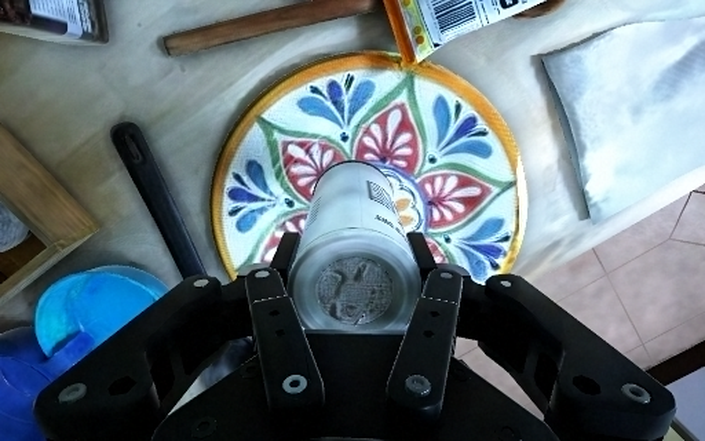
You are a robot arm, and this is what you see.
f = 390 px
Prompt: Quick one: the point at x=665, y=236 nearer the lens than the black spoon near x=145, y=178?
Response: no

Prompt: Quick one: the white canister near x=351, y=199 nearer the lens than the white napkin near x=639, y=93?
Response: yes

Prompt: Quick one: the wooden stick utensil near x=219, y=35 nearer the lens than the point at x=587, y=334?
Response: no

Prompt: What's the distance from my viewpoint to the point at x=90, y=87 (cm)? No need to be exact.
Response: 30

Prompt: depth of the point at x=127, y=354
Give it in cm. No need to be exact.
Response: 10

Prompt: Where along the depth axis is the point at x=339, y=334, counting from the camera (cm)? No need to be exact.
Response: 11

